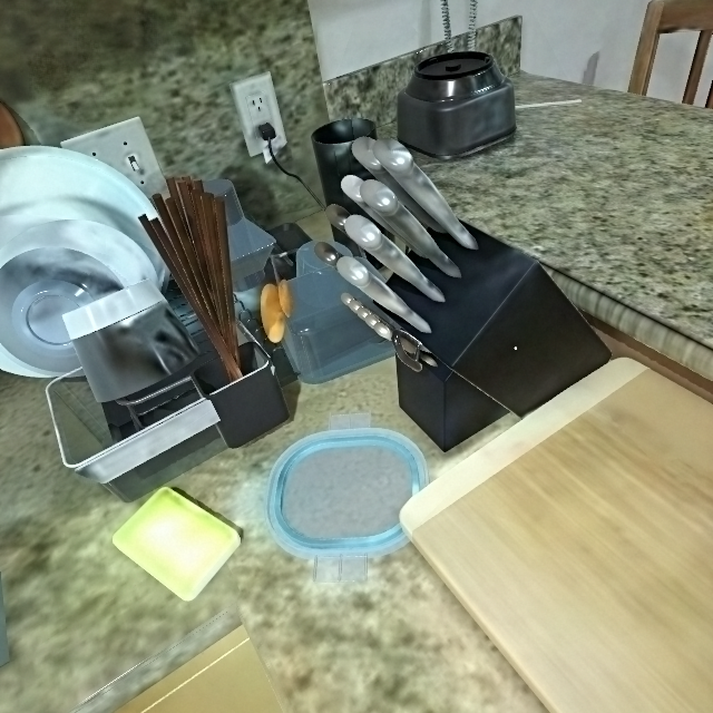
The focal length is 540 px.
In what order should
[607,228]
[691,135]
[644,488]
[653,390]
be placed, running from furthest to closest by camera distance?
[691,135], [607,228], [653,390], [644,488]

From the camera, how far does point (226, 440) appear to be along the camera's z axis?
59.2 centimetres

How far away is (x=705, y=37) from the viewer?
3.629 ft

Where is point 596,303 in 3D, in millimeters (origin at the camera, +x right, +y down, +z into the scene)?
(251, -55, 563)

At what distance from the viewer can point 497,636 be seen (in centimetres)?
41.2

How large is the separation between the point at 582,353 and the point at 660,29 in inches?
38.52

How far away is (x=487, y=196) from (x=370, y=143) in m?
0.369

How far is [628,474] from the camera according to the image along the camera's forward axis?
49.6 centimetres

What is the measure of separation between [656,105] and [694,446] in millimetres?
652

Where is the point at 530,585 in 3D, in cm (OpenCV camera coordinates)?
(14.1, 18.5, 43.6)

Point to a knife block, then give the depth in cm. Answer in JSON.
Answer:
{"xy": [485, 312], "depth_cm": 45.3}

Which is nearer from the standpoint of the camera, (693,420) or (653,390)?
(693,420)

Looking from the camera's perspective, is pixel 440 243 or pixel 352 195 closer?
pixel 352 195

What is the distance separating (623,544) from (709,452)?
0.134 metres

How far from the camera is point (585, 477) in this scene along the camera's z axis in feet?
1.641

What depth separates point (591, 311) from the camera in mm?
576

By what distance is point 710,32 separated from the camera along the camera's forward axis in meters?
1.099

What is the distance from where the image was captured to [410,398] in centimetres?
58.7
